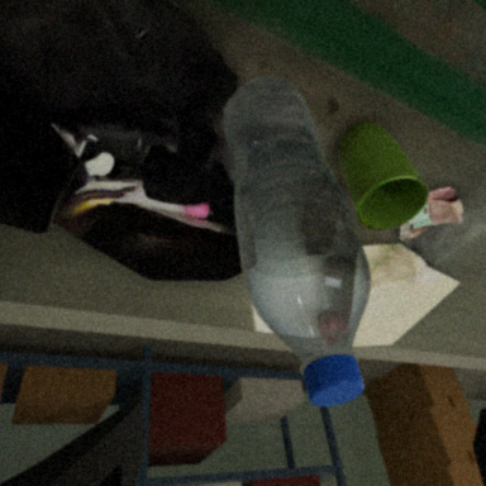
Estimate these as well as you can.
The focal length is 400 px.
Measured from the fingertips, the surface at (81, 86) is three hundred twenty-seven millimetres away.
Of the green cup and the thin strip, the one the claw is nearest to is the green cup.
Depth-wise, along the approach, the clear water bottle at (298, 261) lies in front of the fingers by one hundred twenty-six millimetres.
Measured at the fingertips, my distance to the surface at (391, 96) is three hundred eighty-two millimetres.
The surface at (115, 149) has a depth from the camera of three hundred sixty-nine millimetres.
